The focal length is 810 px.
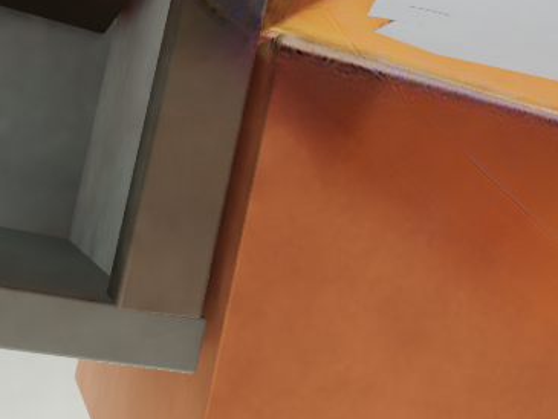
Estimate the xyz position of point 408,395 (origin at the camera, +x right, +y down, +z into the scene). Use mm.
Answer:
(71, 101, 438)

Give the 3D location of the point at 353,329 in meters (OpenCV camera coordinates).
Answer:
(0.039, 0.063, 0.425)

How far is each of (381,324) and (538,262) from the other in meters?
0.105

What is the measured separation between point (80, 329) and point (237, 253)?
3.27 inches

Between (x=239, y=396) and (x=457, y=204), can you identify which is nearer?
(x=239, y=396)

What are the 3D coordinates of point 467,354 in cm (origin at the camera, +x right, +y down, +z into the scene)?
(10.5, 8.1, 44.9)

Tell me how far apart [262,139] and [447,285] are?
13.2 cm

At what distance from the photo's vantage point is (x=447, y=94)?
43.8cm

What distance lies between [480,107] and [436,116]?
0.094ft

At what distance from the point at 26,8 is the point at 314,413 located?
20.68 inches

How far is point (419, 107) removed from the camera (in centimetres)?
43.3

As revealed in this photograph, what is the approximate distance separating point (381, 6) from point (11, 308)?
215 mm

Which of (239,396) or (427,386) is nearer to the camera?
(239,396)

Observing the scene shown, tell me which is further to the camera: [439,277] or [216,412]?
[439,277]

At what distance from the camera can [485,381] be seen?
453 millimetres

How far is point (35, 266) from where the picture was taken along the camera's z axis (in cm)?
49.3

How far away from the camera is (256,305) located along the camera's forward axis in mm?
407

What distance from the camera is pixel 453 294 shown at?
1.457ft

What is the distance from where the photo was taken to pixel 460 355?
1.468 feet

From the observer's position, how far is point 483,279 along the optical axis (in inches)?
17.73

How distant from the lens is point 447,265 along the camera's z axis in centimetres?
44.2
